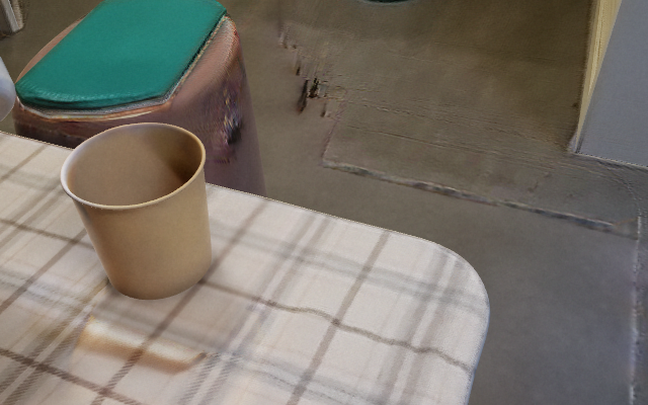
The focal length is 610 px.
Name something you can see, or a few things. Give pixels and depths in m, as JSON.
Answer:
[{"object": "tan cup", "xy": [160, 240], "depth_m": 0.371}]

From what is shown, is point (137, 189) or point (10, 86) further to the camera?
point (137, 189)

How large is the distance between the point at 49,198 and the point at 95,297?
0.124 meters

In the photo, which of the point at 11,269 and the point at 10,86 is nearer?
the point at 10,86

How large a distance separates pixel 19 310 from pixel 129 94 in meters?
0.352

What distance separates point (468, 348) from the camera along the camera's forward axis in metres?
0.374

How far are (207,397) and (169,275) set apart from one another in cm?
8.5

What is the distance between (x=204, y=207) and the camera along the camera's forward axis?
0.394m

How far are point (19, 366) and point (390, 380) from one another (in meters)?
0.224

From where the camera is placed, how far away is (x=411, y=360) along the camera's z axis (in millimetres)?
368

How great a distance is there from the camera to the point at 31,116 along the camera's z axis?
690 millimetres

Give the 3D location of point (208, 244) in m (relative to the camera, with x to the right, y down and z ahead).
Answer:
(-0.079, 0.029, 0.416)

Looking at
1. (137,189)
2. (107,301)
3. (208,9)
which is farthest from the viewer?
(208,9)

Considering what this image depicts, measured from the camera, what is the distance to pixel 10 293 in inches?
16.26

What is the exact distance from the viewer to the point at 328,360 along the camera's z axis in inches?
14.51

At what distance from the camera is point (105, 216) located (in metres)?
0.353

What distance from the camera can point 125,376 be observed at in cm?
36.2

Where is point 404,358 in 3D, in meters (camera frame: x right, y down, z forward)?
(0.049, 0.095, 0.369)
